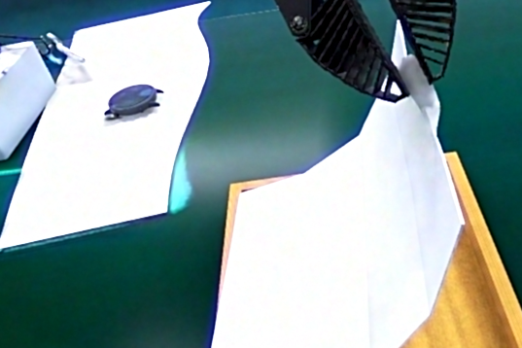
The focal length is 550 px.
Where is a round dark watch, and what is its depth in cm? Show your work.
Position in the image: (124, 100)
Edges: (108, 106), (164, 92)
Apparent size = sqrt((164 - 108)^2 + (106 - 92)^2) = 58 px
Physical size ≈ 5.4 cm
Depth = focal length * physical size / apparent size = 550 * 5.4 / 58 = 51.2 cm
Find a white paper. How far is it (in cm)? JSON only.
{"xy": [320, 332], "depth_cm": 26.2}
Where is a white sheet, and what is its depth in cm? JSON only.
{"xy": [85, 192], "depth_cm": 44.6}
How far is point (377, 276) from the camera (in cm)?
25.2
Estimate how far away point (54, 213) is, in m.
0.43
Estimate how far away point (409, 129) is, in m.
0.25
